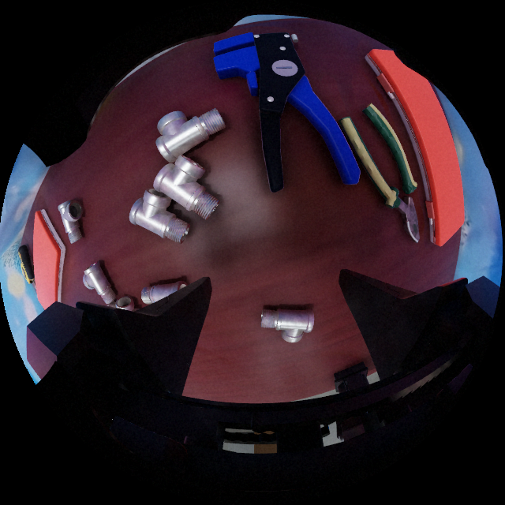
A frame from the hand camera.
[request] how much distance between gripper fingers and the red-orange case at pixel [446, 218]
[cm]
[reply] 23.0 cm.
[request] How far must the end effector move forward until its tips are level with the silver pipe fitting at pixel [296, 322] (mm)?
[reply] 32 mm.
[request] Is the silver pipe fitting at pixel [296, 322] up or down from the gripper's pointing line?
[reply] Down.
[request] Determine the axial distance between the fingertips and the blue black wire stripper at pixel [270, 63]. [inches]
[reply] 1.2 in.
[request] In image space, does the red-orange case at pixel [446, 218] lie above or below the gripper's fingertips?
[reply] Above.
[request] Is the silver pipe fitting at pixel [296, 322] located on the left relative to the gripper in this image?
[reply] No.
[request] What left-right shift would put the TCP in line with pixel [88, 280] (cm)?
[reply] Left: 22.5 cm.
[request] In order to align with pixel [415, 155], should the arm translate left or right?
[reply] Right.
